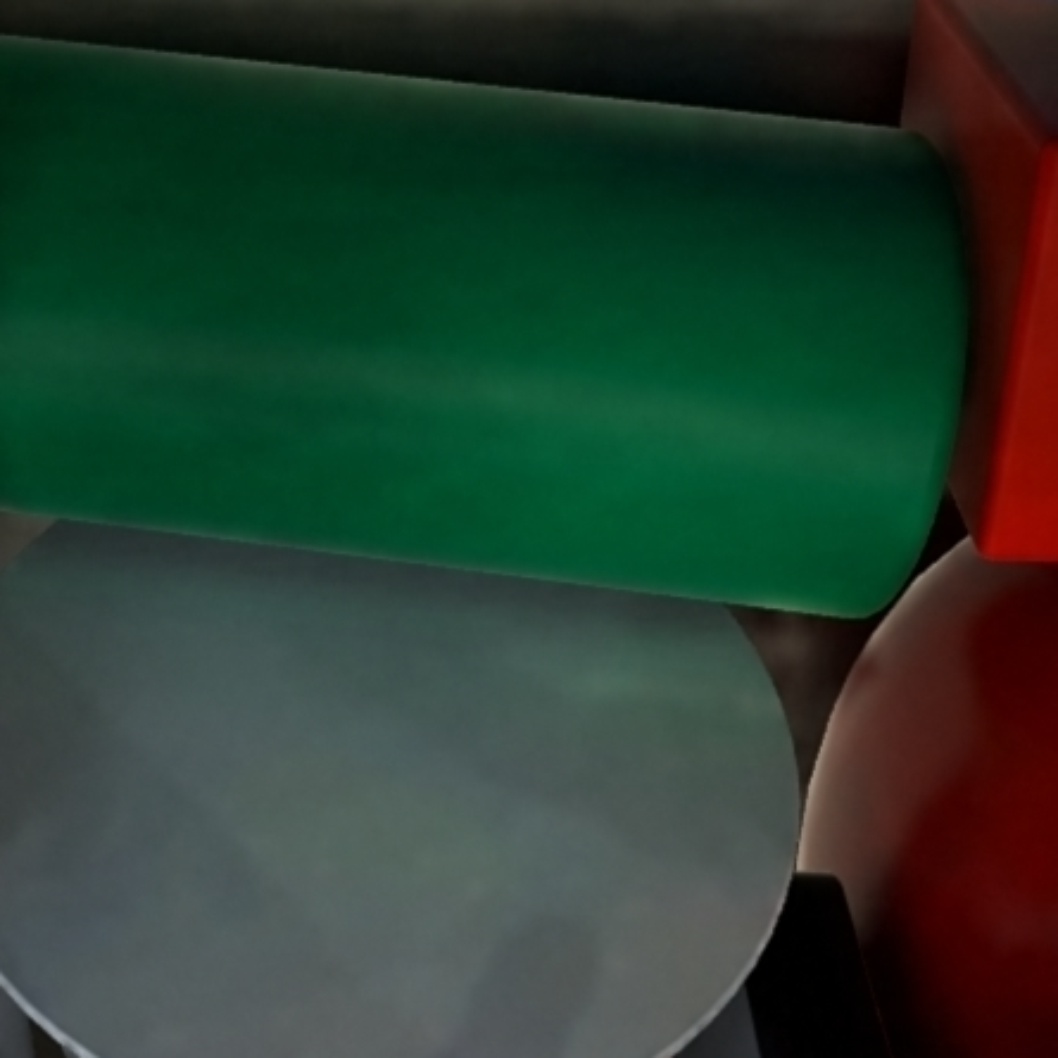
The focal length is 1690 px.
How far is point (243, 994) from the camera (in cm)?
8.5
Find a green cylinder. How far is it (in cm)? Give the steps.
Pixel: (179, 205)
Edges: (375, 558), (429, 78)
Apparent size = √((429 - 375)² + (558 - 78)²) = 483 px
True size ≈ 2.8 cm
Depth = focal length · true size / apparent size = 1690 · 2.8 / 483 = 9.8 cm
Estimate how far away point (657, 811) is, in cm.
9.4
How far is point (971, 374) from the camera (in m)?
0.09
